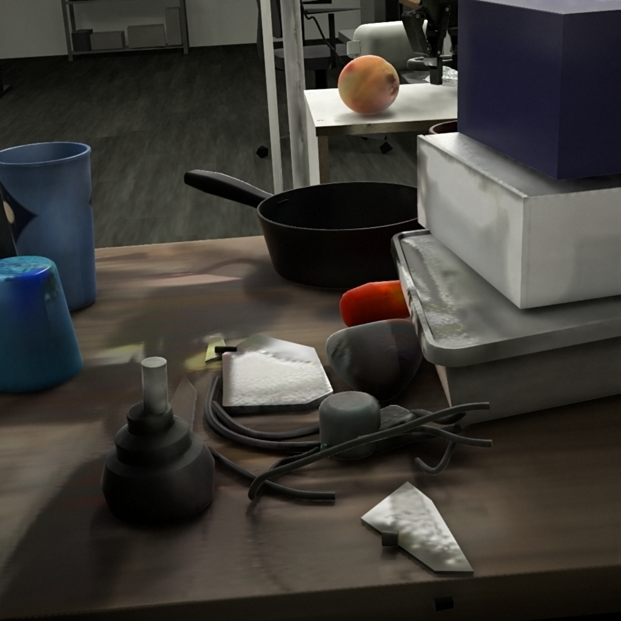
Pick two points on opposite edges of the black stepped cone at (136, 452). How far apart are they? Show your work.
True size: about 5.4 cm
Edge pixels: (103, 469), (189, 427)
Apparent size = sqrt((189 - 103)^2 + (469 - 427)^2) = 96 px
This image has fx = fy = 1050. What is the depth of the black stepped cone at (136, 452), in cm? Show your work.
Depth = focal length * true size / apparent size = 1050 * 5.4 / 96 = 59.1 cm
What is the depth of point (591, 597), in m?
0.538
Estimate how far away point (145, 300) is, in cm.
94.3
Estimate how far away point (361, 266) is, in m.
0.923
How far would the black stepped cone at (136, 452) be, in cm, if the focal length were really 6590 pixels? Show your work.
Depth = focal length * true size / apparent size = 6590 * 5.4 / 96 = 370.7 cm
